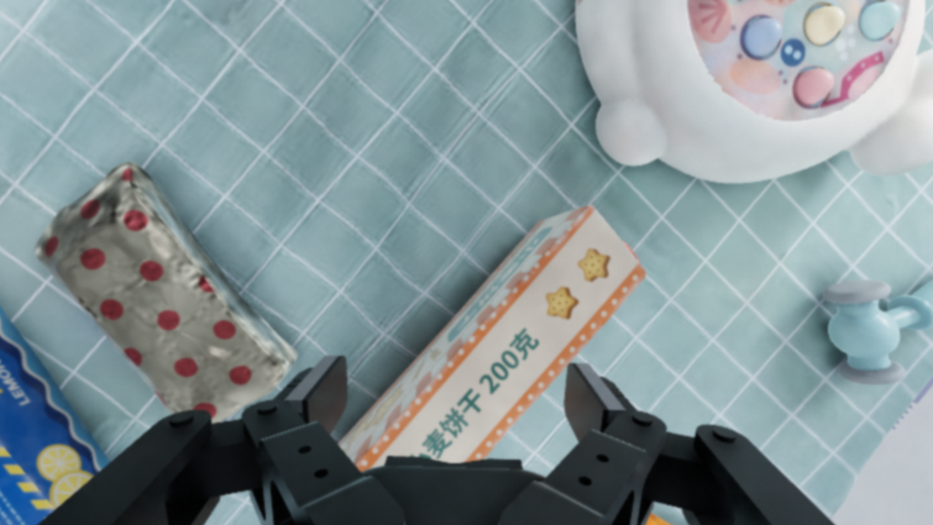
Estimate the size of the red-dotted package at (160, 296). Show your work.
Physical size ≈ 14.8 cm
Edge pixels: (77, 197), (249, 403)
Size in pixels = sqrt((249 - 77)^2 + (403 - 197)^2) = 268 px
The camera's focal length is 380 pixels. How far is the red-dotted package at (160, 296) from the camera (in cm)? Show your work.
Depth = focal length * physical size / size in pixels = 380 * 14.8 / 268 = 21.0 cm
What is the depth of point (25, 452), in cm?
21.6
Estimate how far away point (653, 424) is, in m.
0.102
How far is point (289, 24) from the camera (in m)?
0.240
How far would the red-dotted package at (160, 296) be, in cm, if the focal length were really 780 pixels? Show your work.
Depth = focal length * physical size / size in pixels = 780 * 14.8 / 268 = 43.1 cm
